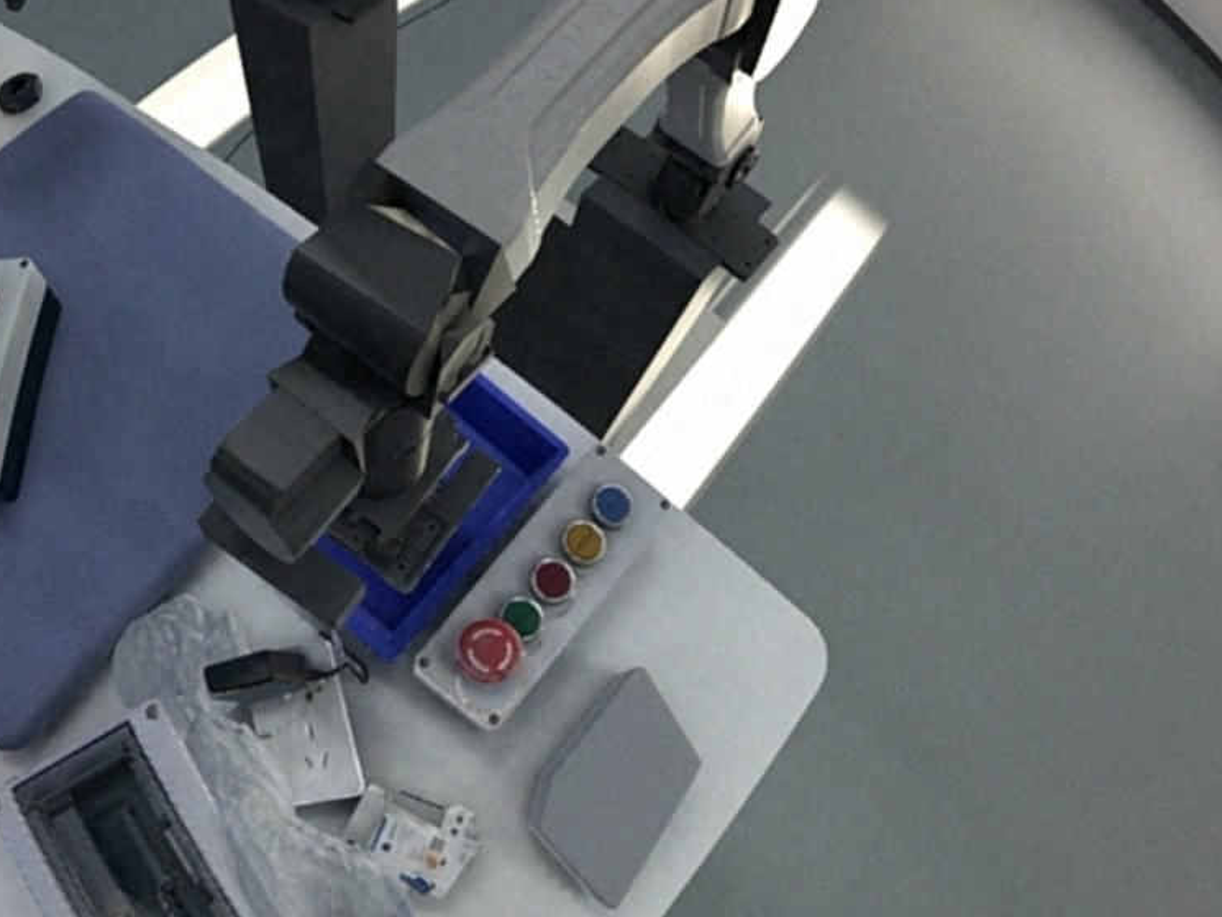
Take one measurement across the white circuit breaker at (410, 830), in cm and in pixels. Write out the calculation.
True span ≈ 8.2 cm
Edges: (364, 795), (462, 870)
Span in pixels = √((462 − 364)² + (870 − 795)²) = 123 px
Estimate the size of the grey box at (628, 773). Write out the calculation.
True span ≈ 12.5 cm
Edges: (559, 862), (675, 715)
Span in pixels = √((675 − 559)² + (862 − 715)²) = 187 px
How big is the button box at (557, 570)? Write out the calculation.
True span ≈ 20.6 cm
Edges: (447, 703), (639, 472)
Span in pixels = √((639 − 447)² + (703 − 472)²) = 300 px
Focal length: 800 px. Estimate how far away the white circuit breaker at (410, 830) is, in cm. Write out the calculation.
Distance from the camera = focal length × true span / span in pixels = 800 × 8.2 / 123 = 53.3 cm
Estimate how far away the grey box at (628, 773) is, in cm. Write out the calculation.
Distance from the camera = focal length × true span / span in pixels = 800 × 12.5 / 187 = 53.5 cm
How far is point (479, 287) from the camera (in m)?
0.29
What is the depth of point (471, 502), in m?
0.48
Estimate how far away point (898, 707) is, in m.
1.38
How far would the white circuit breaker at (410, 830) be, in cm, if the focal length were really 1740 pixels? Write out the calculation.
Distance from the camera = focal length × true span / span in pixels = 1740 × 8.2 / 123 = 116.0 cm
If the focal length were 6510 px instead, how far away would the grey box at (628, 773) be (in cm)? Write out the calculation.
Distance from the camera = focal length × true span / span in pixels = 6510 × 12.5 / 187 = 435.2 cm
